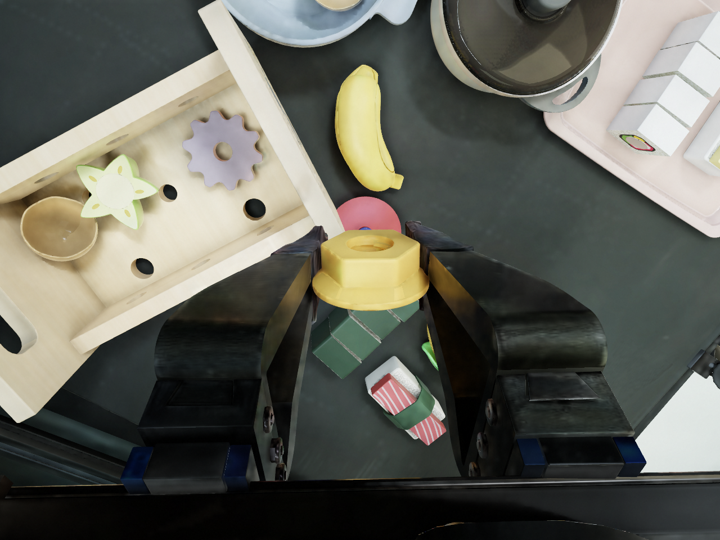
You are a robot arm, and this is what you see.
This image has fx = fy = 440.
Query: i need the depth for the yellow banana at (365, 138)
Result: approximately 30.5 centimeters
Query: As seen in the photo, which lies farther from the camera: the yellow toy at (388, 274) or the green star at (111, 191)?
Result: the green star
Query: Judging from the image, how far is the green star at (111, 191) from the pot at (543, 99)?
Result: approximately 29.3 centimeters
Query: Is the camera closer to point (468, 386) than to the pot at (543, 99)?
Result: yep
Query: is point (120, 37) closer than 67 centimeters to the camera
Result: yep
